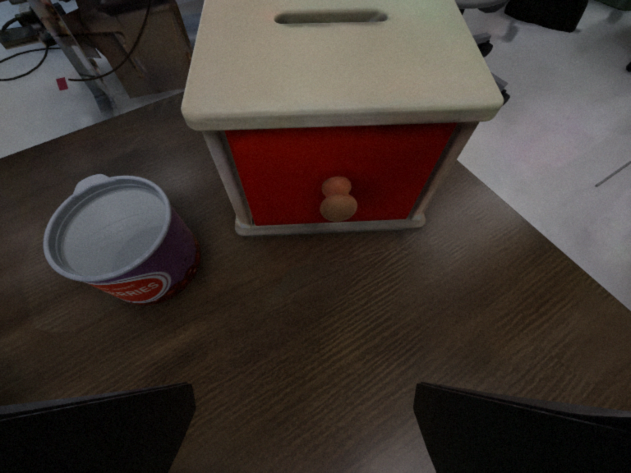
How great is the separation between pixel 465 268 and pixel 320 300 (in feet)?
0.348

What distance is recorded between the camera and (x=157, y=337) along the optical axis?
0.188 metres

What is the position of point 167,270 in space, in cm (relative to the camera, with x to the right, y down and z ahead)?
(-8.8, 2.0, 17.7)

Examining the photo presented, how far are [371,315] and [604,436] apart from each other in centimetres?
16.1

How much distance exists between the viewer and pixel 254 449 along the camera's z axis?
0.161 meters

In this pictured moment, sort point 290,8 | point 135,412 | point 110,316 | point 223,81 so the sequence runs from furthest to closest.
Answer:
point 110,316 > point 290,8 > point 223,81 > point 135,412

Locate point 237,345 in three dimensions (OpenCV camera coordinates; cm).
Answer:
(-4.9, 6.8, 18.6)

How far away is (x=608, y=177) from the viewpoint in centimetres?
117.1

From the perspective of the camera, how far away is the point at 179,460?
6.22 inches

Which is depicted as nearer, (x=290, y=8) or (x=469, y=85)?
(x=469, y=85)

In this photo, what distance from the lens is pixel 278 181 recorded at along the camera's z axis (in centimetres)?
17.7

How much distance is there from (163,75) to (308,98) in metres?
1.488

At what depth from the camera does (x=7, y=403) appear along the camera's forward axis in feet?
0.556

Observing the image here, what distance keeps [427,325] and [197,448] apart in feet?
0.496

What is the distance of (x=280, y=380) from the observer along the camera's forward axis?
177 millimetres

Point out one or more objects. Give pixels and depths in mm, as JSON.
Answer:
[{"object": "purple container", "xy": [168, 267], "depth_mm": 176}]

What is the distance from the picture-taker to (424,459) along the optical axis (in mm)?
159

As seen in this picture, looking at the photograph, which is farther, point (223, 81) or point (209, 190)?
point (209, 190)
